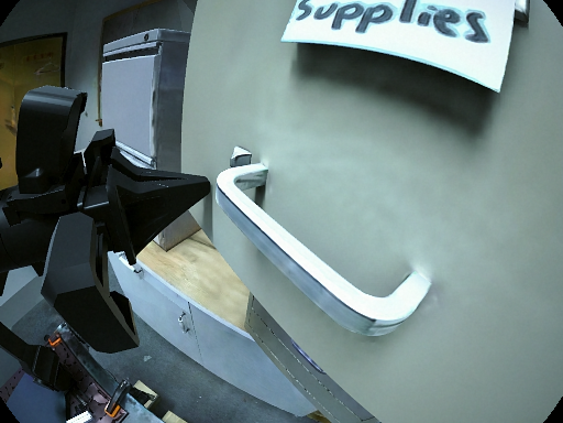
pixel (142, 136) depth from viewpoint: 20.4 inches
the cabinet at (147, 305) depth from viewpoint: 37.0 inches
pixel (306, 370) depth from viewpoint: 15.3 inches
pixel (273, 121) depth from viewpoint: 4.0 inches
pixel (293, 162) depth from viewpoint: 3.9 inches
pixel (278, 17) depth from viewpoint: 3.2 inches
